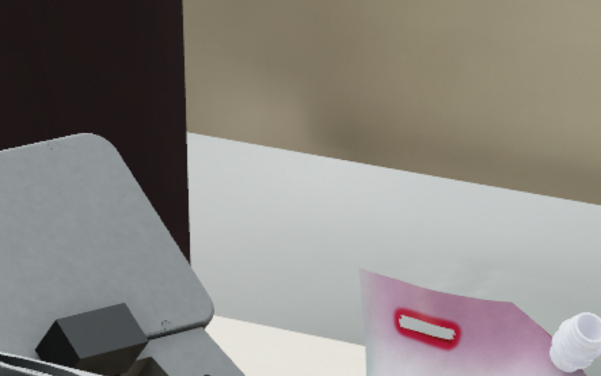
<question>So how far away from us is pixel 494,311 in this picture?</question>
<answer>Somewhere near 2.36 metres.</answer>
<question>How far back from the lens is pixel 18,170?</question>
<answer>It's roughly 2.41 metres from the lens.</answer>
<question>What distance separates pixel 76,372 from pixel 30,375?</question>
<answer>About 0.04 metres.</answer>
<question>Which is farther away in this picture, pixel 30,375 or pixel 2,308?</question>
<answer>Pixel 2,308.</answer>
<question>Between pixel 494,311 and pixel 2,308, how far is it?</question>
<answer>Approximately 0.22 metres.</answer>
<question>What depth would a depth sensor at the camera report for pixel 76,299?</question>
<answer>Somewhere near 2.37 metres.</answer>
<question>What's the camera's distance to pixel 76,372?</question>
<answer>Somewhere near 1.54 metres.</answer>
